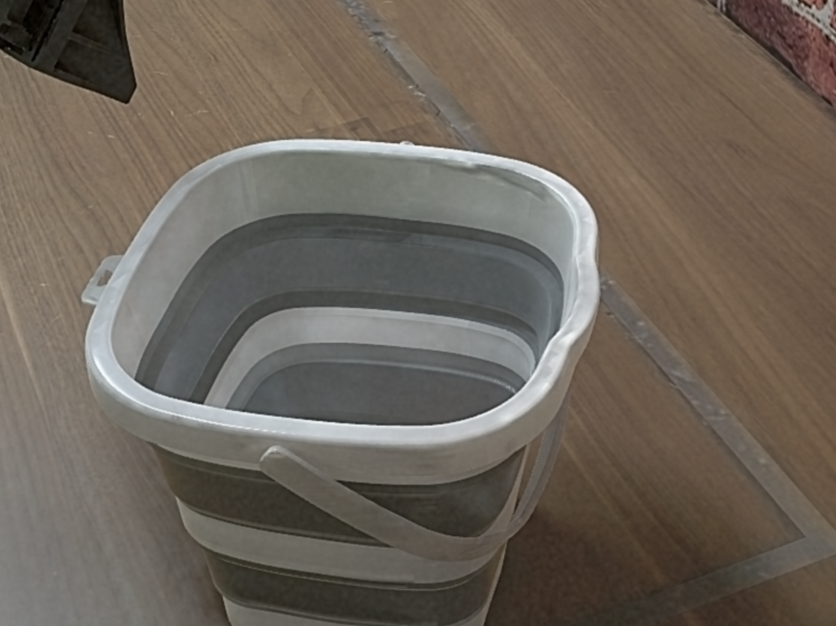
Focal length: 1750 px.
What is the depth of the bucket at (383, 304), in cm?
89.5
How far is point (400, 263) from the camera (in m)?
0.977
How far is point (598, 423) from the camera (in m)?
1.069
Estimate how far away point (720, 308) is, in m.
1.158
